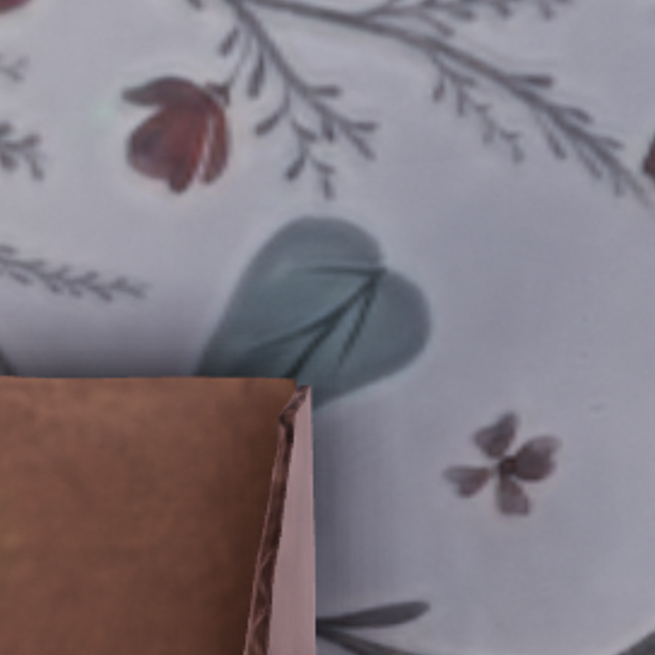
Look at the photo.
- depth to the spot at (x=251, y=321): 0.111 m.
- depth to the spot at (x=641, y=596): 0.113 m.
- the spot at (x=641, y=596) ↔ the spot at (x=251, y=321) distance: 0.052 m.
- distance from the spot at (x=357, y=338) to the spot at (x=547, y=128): 0.030 m.
